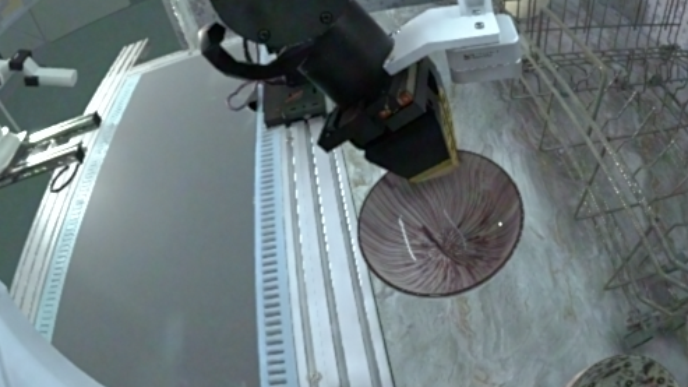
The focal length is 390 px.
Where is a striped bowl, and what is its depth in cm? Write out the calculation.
Position in the image: (483, 213)
Opposite edges: (361, 254), (523, 202)
Apparent span = √((523 - 361)² + (254 - 202)²) = 170 px
True span ≈ 11.3 cm
Distance from the camera = focal length × true span / apparent span = 390 × 11.3 / 170 = 25.9 cm
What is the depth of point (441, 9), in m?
0.229
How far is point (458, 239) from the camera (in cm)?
28.5
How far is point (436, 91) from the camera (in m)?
0.255
